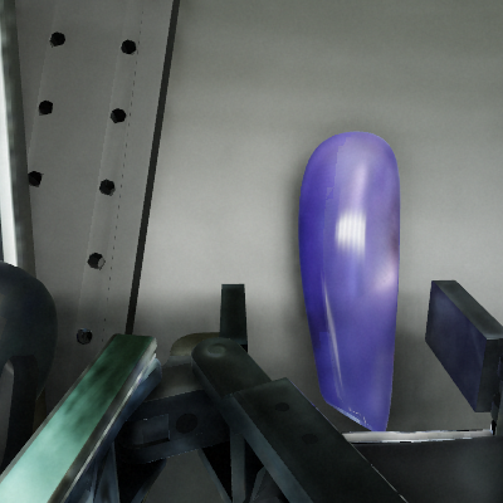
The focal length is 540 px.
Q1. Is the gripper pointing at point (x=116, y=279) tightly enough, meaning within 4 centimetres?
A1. no

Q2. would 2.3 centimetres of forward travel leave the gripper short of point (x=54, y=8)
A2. yes

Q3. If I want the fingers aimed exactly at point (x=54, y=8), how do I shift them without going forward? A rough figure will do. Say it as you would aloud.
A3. left ten centimetres, up nine centimetres

